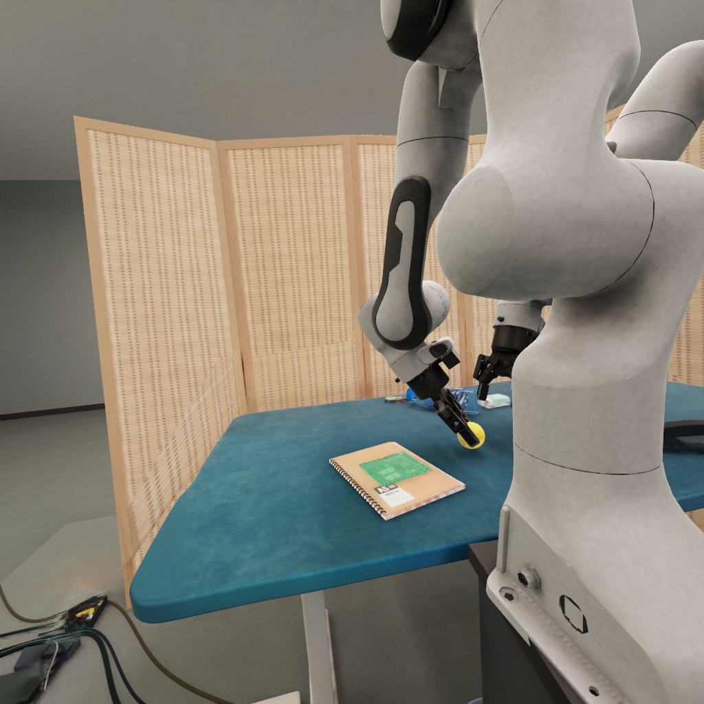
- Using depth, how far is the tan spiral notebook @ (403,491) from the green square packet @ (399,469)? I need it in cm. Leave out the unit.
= 6.0
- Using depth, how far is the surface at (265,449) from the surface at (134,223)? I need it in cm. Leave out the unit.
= 97.6
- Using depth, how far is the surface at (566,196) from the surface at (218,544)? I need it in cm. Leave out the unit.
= 52.6
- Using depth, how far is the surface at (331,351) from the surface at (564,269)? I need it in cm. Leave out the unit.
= 114.2
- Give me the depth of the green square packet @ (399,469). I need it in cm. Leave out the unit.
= 55.3
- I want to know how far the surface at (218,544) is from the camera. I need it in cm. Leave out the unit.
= 41.5
